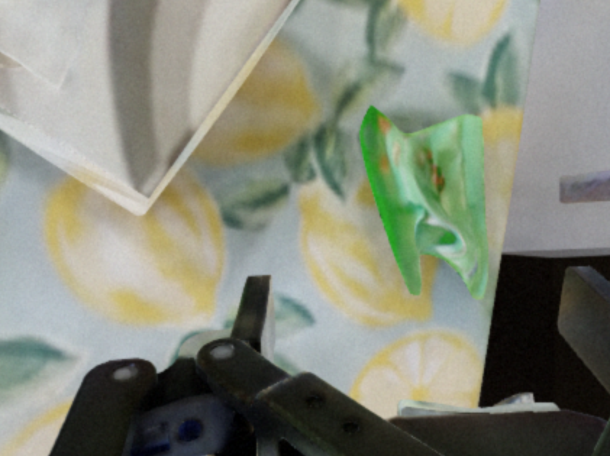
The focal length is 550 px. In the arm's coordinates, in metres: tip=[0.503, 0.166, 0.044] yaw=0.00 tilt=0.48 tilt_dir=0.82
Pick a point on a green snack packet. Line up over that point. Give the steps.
Green snack packet: pixel (439, 213)
Going straight down, the gripper lands at: (316, 264)
Offset right in the picture ≈ 0.048 m
Offset up in the picture ≈ 0.022 m
Picture right, in the arm's axes = (cos(yaw), sin(yaw)) = (cos(0.00), sin(0.00)) = (1.000, 0.000)
Picture up, in the arm's axes = (-sin(yaw), cos(yaw)) = (0.000, 1.000)
Move = offset right × picture right + offset up × picture up = 0.048 × (1.000, 0.000) + 0.022 × (0.000, 1.000) = (0.048, 0.022) m
Goal = tip + move = (0.503, 0.166) + (0.048, 0.022) = (0.551, 0.188) m
Distance to move = √(0.048² + 0.022²) = 0.053 m
Lined up already (within 0.02 m)? 0.053 ≥ 0.02, so no
